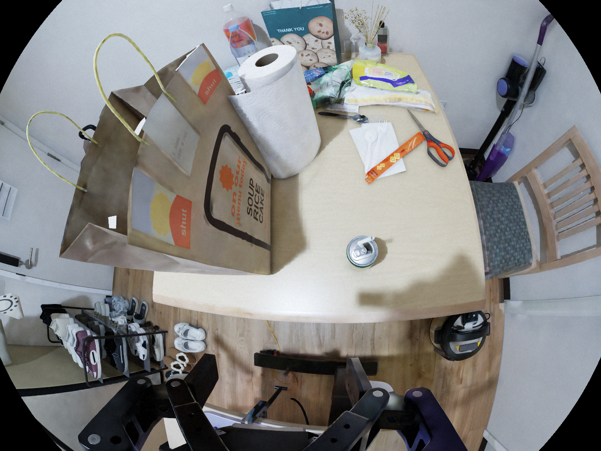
Which has the lower depth value, the paper towel roll at x=281, y=121 or the yellow plastic pack at x=384, y=76?
Answer:
The paper towel roll is closest.
Which has the lower depth value, the wooden chair at x=550, y=250 or the brown paper bag at x=179, y=182?
Answer:
The brown paper bag is closest.
Which has the lower depth value, the shoe rack at x=136, y=360 or the mop at x=496, y=157?
Answer:
The mop is closest.
Which has the lower depth value, the spot at x=241, y=266 or the spot at x=271, y=219?
Answer:
The spot at x=241, y=266 is closest.
